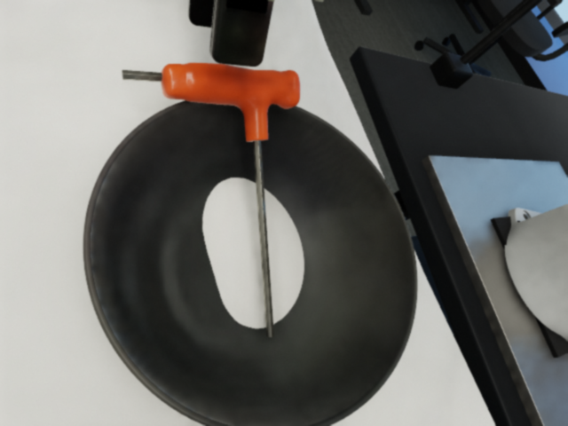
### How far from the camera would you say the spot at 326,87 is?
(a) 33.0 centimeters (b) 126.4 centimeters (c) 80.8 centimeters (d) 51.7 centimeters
a

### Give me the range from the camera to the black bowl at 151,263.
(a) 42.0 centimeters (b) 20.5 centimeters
b

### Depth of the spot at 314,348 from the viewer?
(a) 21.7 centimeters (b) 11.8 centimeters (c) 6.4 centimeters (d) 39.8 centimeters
a

